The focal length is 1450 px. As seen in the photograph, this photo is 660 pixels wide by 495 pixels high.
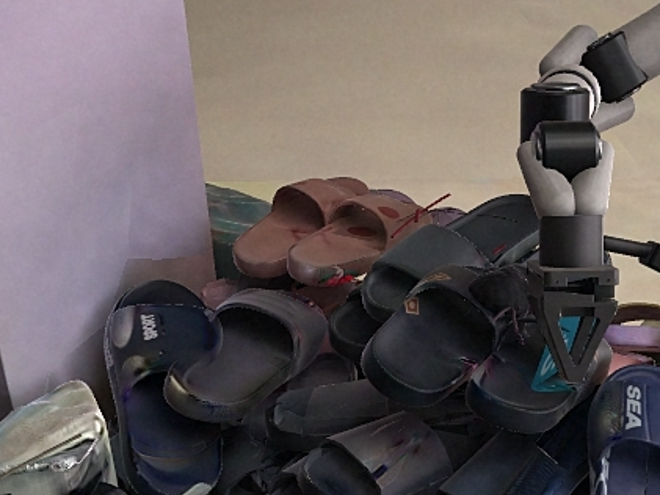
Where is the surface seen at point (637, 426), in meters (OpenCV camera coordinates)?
(0.279, 0.163, 1.305)

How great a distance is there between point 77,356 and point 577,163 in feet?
2.08

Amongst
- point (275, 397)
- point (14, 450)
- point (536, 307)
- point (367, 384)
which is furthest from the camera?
point (275, 397)

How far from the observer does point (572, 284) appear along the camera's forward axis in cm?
132.7

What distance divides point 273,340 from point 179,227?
0.22 m

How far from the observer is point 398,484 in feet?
4.50

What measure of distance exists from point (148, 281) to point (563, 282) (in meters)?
0.59

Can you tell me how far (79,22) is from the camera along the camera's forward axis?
150.3 centimetres

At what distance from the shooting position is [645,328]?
1597 mm

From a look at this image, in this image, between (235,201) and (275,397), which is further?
(235,201)

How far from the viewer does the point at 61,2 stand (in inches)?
57.85

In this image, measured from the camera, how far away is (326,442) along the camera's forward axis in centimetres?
141.9

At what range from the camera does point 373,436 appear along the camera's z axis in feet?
4.62

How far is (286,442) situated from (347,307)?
0.771 feet

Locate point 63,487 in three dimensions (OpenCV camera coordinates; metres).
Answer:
(-0.259, 0.233, 1.400)

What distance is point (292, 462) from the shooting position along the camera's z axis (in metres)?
1.52

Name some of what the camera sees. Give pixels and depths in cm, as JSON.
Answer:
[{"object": "charcoal slippers", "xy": [530, 397], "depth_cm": 135.6}, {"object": "dark navy slipper", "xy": [157, 351], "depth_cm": 155.3}]

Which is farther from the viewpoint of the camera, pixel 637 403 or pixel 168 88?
pixel 168 88
